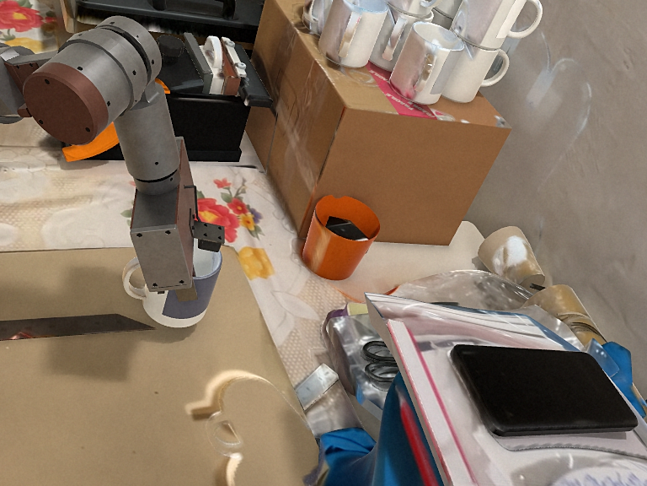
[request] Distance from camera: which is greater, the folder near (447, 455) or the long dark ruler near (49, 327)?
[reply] The long dark ruler.
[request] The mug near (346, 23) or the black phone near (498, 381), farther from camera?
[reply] The mug.
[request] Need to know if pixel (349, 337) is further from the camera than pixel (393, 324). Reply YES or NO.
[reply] YES.
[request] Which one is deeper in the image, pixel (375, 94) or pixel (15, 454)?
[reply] Pixel (375, 94).
